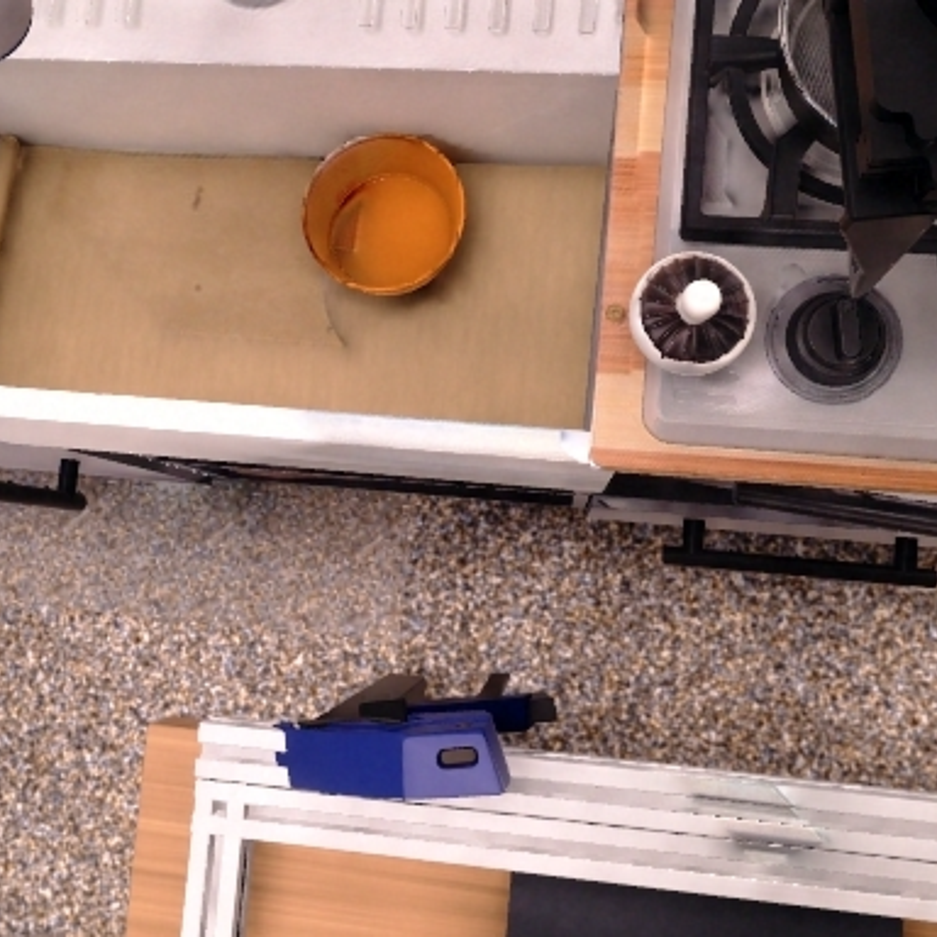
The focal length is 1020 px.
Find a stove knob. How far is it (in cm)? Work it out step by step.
Pixel: (823, 350)
Edge pixels: (835, 290), (835, 387)
Apparent span = 387 - 290 = 97 px
Real span ≈ 3.6 cm
Distance from the camera = focal length × real span / apparent span = 1020 × 3.6 / 97 = 37.9 cm
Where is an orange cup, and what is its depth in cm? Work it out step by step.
Pixel: (386, 233)
Edge pixels: (347, 285), (420, 139)
Apparent span = √((420 - 347)² + (285 - 139)²) = 163 px
Real span ≈ 7.7 cm
Distance from the camera = focal length × real span / apparent span = 1020 × 7.7 / 163 = 48.2 cm
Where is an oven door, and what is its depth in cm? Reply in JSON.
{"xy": [679, 513], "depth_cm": 73.9}
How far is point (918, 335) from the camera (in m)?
0.380
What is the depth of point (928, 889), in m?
0.360
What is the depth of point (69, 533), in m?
0.981
